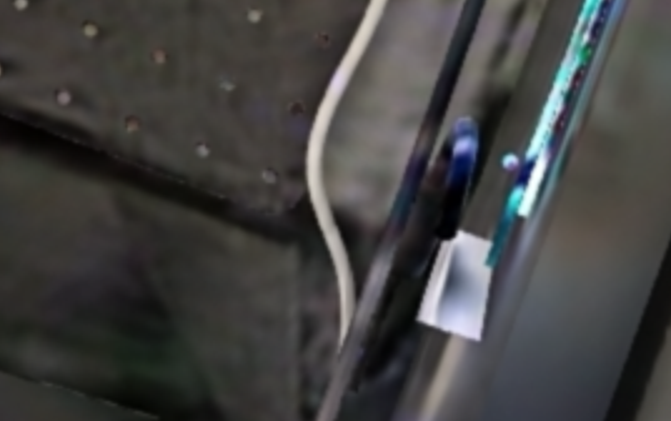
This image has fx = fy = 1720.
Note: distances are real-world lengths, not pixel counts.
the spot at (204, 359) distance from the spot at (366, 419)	6 cm
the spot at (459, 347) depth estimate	51 cm
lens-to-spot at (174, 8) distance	60 cm
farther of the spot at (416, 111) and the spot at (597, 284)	The spot at (416, 111)
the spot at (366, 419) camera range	61 cm
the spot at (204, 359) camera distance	61 cm
